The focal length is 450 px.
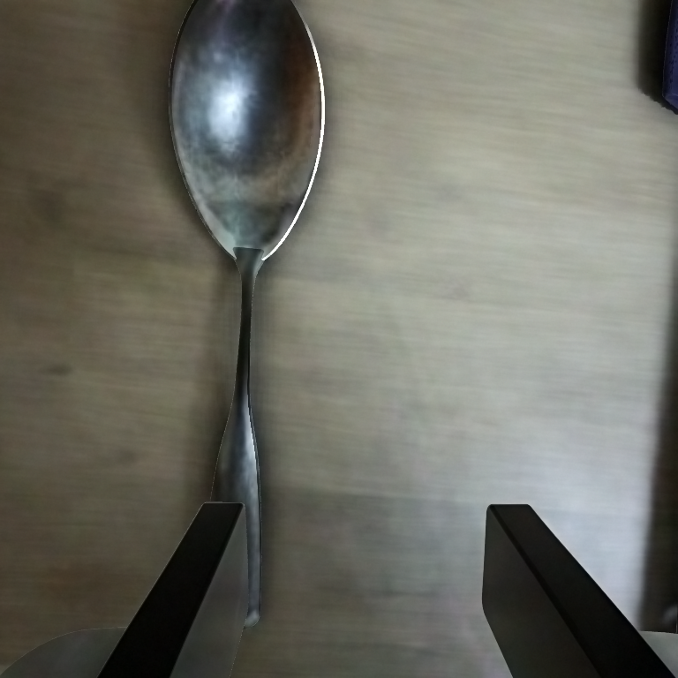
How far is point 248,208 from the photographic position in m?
0.131

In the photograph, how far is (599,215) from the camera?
0.143 meters

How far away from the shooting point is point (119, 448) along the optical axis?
139mm

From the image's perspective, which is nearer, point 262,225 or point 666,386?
point 262,225

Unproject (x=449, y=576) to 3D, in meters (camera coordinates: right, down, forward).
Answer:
(0.038, 0.082, 0.156)

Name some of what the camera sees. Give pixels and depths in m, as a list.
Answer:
- spoon (236, 180): 0.129 m

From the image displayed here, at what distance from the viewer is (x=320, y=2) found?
12.7 centimetres

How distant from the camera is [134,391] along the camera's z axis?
0.451 ft

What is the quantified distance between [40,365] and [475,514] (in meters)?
0.145

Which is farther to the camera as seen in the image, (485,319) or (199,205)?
(485,319)

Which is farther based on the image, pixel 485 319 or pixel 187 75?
pixel 485 319

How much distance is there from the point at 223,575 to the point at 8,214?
12.1cm

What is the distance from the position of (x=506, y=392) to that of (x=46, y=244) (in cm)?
14.7

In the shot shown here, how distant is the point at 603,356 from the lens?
0.493ft

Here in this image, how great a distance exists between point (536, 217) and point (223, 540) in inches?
5.05

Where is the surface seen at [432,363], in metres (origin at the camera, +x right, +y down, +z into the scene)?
(0.030, 0.008, 0.145)

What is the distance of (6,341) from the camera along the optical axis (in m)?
0.132

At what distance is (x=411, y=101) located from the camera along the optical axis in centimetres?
13.3
